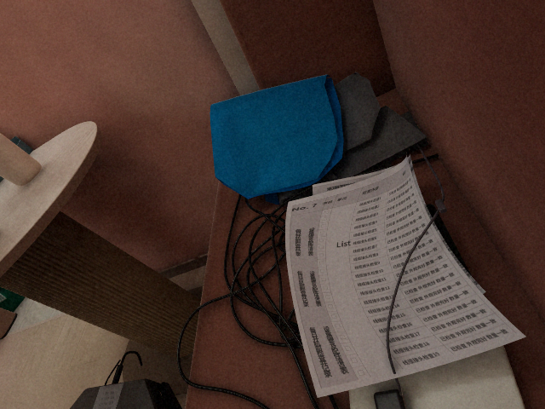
**Is the black cables @ (289,322) or is the cup @ (8,153) the farther one from the camera?**
The cup

**what depth is the white paper @ (319,188) at
I need it in centimeters.**
55.4 cm

**Which object, point (490,228) or the blue cloth bag @ (261,147), has more distance to the camera?**
The blue cloth bag @ (261,147)

**How much is the distance from the white paper @ (319,188) to the cup @ (8,153) in centimeters?**
65.4 cm

**Kindly provide the distance between the black cables @ (289,322) and point (279,371). I need it in centimeters.**
7.4 cm

**What depth would a depth sensor at the camera report for point (51,306) in centimeters?**
85.9 cm

**how far behind point (279,371), depth-wise, is point (351,90) in centimeters?**
16.9 cm

